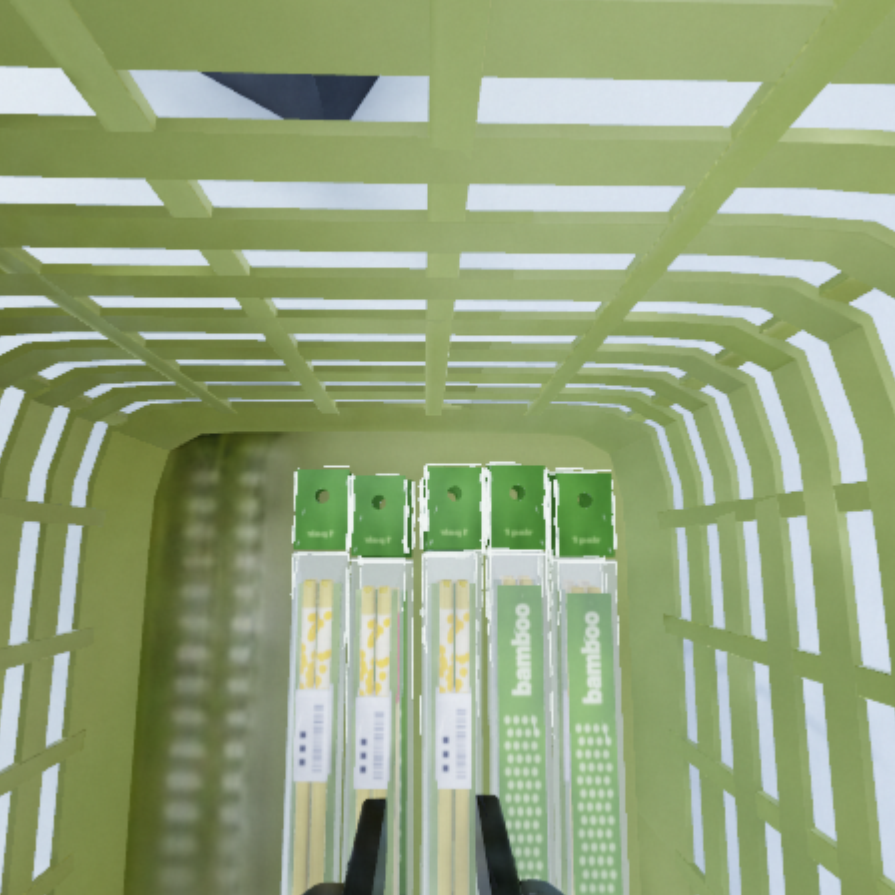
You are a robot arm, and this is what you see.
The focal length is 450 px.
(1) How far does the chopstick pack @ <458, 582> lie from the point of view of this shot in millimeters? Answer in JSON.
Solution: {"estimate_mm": 191}
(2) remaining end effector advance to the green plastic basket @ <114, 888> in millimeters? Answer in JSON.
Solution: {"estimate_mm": 70}
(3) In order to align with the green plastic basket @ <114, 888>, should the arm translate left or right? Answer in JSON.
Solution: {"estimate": "left"}
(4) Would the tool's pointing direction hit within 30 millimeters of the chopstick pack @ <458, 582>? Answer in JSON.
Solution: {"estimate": false}
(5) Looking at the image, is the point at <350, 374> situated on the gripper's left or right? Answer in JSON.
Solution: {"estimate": "left"}
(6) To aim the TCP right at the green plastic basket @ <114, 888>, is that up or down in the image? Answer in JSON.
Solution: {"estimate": "down"}
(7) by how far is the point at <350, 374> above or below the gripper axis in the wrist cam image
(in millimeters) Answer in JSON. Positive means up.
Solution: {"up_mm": 136}
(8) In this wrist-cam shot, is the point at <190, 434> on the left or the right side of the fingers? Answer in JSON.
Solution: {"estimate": "left"}
